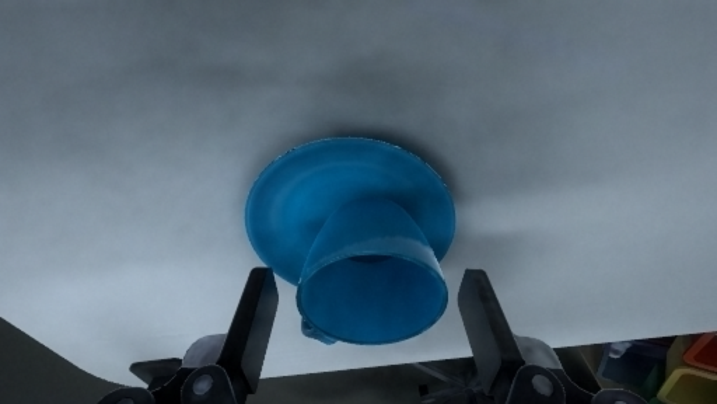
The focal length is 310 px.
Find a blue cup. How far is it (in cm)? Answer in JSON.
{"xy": [378, 248], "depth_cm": 10.3}
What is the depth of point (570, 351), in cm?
148.0
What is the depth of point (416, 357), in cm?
23.6
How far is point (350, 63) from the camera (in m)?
0.113
